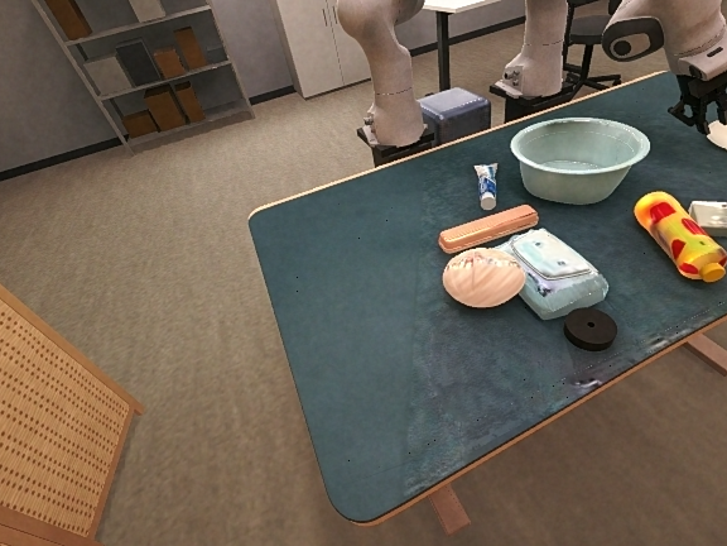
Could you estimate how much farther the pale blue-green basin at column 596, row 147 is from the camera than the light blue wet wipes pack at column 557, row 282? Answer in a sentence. The pale blue-green basin at column 596, row 147 is farther by 27.4 centimeters.
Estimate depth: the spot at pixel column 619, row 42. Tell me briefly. 71.1 centimeters.
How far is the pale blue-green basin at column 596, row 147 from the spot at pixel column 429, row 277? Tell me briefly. Best guess: 51.8 centimeters.
